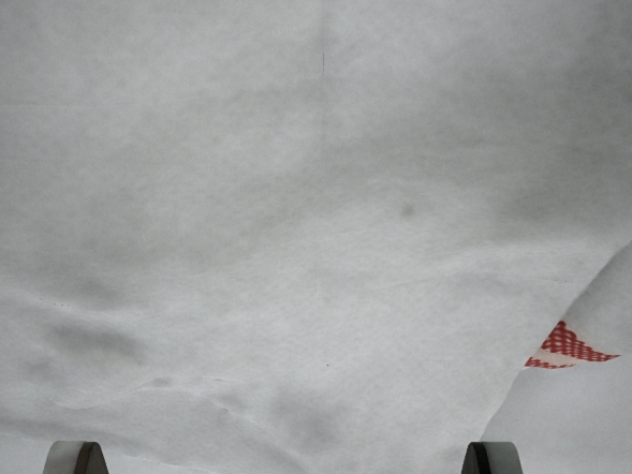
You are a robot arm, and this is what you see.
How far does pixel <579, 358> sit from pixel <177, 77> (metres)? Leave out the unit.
0.116
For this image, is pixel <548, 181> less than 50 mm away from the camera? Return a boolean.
False
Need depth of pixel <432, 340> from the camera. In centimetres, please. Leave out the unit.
15.0
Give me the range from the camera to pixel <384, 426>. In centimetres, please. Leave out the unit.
16.0
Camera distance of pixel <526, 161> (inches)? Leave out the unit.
4.1
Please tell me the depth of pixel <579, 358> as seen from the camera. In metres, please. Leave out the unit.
0.164
